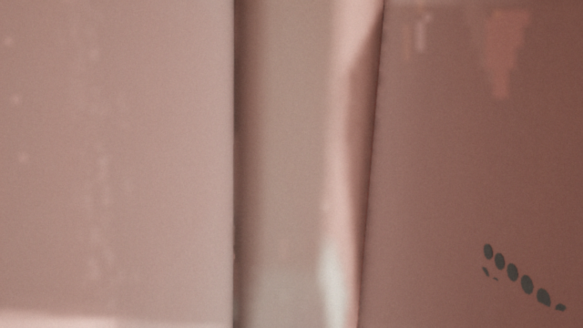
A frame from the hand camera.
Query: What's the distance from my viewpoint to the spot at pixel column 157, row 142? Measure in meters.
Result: Somewhere near 0.07 meters.
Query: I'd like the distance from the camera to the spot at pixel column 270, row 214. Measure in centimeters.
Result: The depth is 17 centimeters.
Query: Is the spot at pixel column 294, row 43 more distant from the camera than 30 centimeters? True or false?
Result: false
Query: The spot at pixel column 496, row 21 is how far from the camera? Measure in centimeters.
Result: 7 centimeters from the camera.
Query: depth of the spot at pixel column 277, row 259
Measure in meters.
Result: It's about 0.18 meters away.
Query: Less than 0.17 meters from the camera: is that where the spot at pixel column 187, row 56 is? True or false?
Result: true
